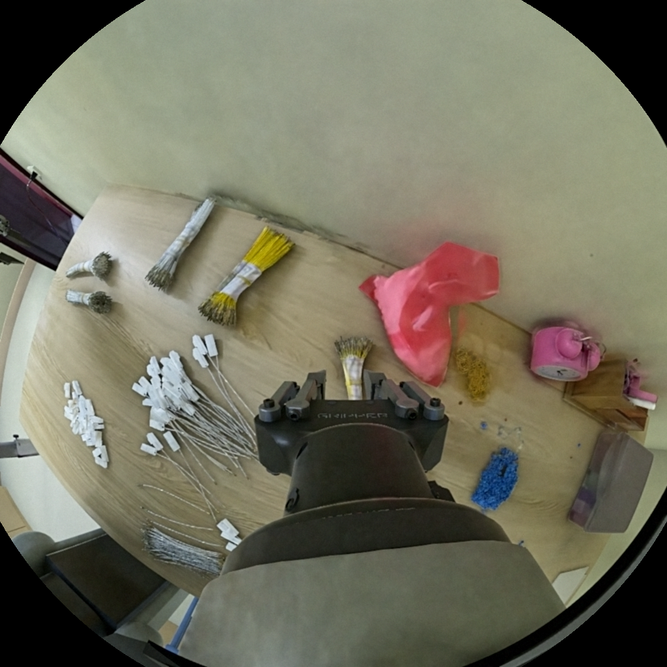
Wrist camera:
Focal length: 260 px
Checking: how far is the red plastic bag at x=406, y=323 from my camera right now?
About 9.9 inches.
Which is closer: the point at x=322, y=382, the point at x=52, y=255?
The point at x=322, y=382.
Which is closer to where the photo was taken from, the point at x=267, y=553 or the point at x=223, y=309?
The point at x=267, y=553.
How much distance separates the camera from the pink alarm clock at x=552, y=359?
About 9.3 inches.
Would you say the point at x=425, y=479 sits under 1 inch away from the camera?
No.
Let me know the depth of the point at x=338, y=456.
About 2.8 inches.
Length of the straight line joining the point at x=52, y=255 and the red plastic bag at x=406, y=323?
About 71.5 inches.
